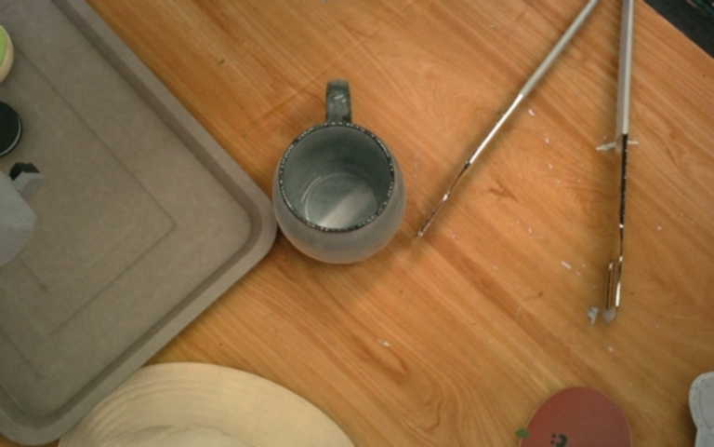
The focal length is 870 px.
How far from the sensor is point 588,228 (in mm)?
676

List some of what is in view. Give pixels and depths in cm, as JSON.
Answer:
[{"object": "grey cup", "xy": [323, 196], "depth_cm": 67.4}]

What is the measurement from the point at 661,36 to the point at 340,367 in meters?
0.376

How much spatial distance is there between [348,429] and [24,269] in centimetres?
27.7

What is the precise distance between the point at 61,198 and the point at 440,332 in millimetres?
313

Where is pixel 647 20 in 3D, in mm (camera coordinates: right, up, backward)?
(240, 167, -718)

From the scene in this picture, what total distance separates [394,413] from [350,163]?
0.193 m

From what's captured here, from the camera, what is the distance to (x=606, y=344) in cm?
65.5

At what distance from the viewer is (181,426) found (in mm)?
543

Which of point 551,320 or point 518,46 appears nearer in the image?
point 551,320

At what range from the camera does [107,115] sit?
0.699 meters

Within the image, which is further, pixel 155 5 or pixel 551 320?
pixel 155 5

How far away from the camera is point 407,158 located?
0.691 metres

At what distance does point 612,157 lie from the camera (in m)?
0.690

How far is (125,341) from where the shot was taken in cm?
65.6

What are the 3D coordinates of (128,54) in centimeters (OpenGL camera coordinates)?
(-18.4, 13.6, -70.1)

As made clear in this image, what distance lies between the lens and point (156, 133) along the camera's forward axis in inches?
27.39
